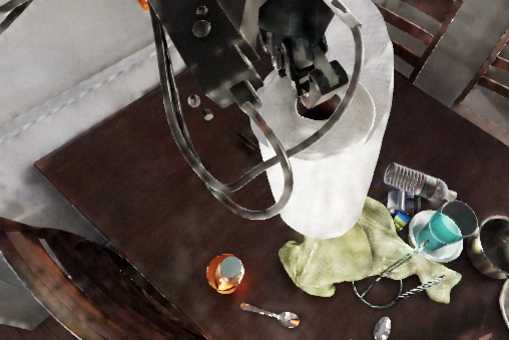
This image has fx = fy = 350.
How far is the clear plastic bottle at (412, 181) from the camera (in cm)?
94.2
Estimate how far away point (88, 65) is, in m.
0.853
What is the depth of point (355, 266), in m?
0.833
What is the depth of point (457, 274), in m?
0.835
